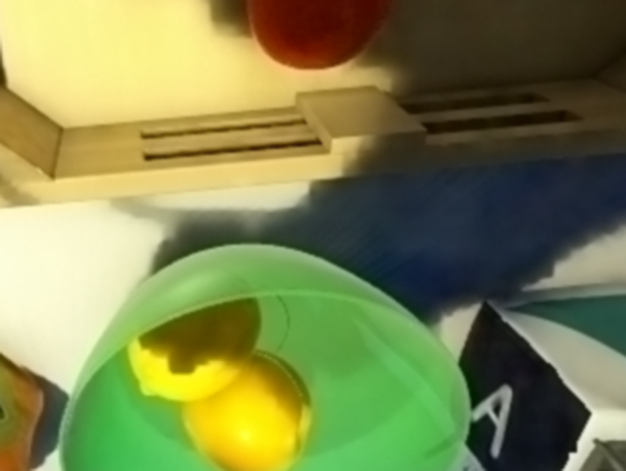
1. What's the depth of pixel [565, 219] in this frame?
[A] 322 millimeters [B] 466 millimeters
A
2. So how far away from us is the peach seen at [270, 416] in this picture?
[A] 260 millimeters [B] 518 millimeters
A
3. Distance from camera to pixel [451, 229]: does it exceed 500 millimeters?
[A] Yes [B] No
B
